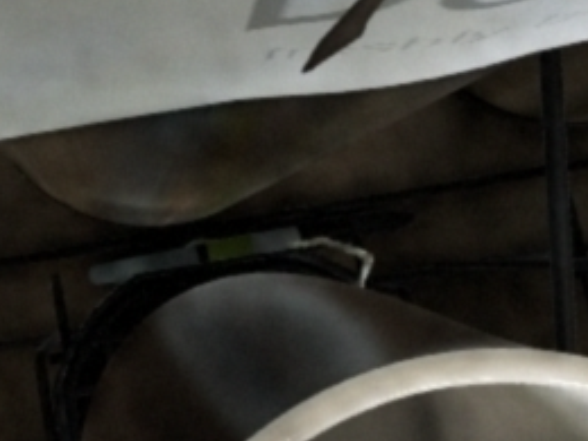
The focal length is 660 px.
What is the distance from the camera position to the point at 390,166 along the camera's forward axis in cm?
32.7

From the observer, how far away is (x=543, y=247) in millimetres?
334

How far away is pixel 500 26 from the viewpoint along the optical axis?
56mm

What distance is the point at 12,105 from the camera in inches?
1.99

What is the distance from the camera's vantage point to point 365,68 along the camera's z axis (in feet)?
0.201

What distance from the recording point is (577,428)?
0.369ft

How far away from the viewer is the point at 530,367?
75 millimetres

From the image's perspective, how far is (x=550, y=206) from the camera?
196mm

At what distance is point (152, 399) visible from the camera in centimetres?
10.0
